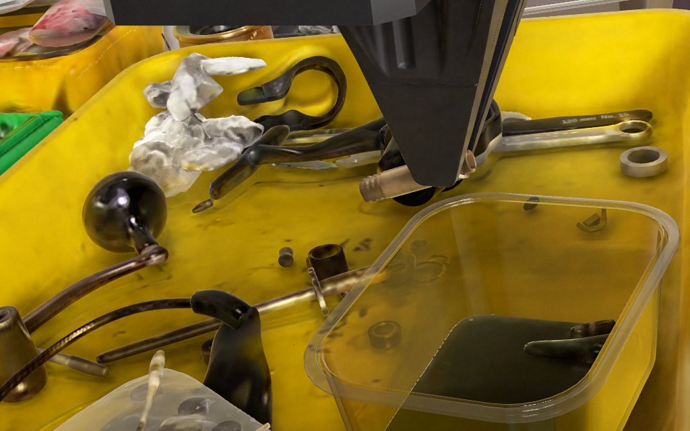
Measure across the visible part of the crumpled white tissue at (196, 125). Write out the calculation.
Actual size ≈ 6.1 cm
Edges: (191, 185), (204, 55)
Apparent size = √((204 − 191)² + (185 − 55)²) = 131 px
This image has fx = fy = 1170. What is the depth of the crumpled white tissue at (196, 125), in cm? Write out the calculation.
Distance = focal length × actual size / apparent size = 1170 × 6.1 / 131 = 54.5 cm
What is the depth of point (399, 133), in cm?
29.5
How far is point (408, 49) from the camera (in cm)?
27.9
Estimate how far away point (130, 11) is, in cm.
20.9
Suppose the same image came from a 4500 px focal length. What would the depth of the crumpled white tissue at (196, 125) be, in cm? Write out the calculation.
Distance = focal length × actual size / apparent size = 4500 × 6.1 / 131 = 209.5 cm
